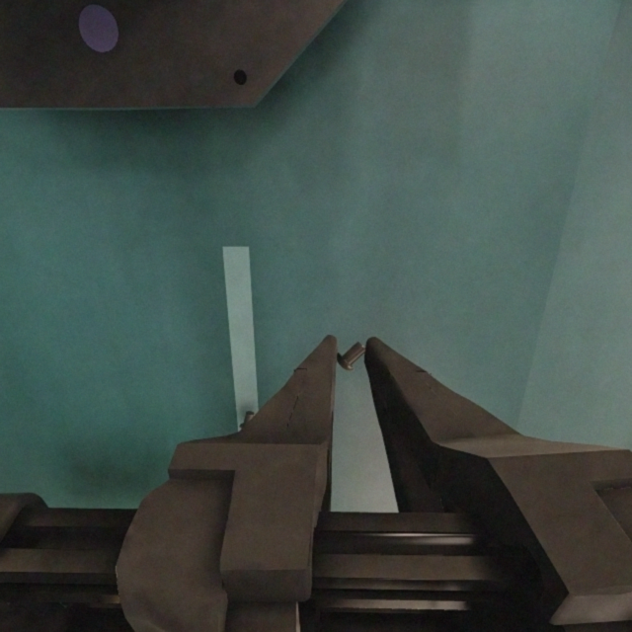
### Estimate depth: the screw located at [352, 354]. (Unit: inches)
5.1 in

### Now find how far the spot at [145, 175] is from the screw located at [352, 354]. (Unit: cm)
11.5 cm

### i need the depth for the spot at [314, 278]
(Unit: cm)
17.2 cm

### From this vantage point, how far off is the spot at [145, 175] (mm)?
156 mm

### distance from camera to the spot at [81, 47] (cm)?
10.6 cm

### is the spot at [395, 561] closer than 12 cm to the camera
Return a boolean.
true

